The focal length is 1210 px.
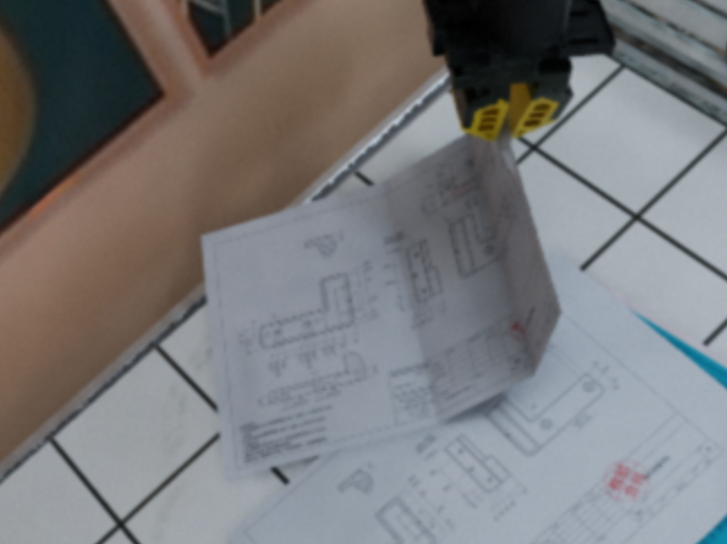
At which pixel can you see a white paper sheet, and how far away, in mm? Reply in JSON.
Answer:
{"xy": [606, 432], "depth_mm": 760}

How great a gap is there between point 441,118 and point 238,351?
9.49 inches

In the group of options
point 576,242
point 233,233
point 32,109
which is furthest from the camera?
point 233,233

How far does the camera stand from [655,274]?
817 millimetres

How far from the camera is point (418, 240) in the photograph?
0.869 metres

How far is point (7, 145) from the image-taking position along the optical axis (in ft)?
2.586

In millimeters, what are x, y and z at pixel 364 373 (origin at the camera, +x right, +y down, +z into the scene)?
(1, 70, 827)

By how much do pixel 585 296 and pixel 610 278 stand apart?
23mm

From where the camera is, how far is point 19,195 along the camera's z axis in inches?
32.13

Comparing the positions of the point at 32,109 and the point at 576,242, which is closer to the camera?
the point at 32,109

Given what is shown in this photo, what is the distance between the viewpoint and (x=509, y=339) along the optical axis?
0.782 metres

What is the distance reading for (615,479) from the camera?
0.742 metres

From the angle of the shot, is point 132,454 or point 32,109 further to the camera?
point 132,454

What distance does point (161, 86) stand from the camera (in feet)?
2.786

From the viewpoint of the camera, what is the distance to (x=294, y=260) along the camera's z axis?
0.896 metres

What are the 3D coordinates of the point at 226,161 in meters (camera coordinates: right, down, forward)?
(-0.105, -0.085, 0.934)

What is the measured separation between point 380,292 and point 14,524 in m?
0.303

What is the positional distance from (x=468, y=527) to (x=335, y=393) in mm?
136
